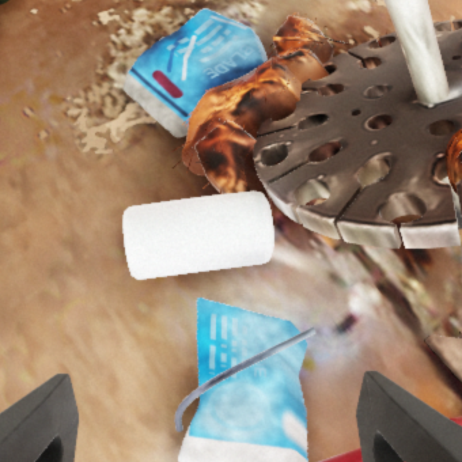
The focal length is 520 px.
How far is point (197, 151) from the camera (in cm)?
19.1
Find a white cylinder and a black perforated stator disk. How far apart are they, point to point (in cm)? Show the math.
White cylinder: pixel (208, 218), depth ≈ 17.6 cm
Black perforated stator disk: pixel (438, 99), depth ≈ 15.9 cm
Offset in the image plane ≈ 8.9 cm
Depth offset = 17.6 − 15.9 = 1.7 cm
Total distance = √(offset in the image plane² + depth offset²) = √(8.9² + 1.7²) = 9.1 cm
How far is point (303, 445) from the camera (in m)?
0.183
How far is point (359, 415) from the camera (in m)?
0.118
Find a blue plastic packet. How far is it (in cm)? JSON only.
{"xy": [256, 400], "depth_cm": 17.9}
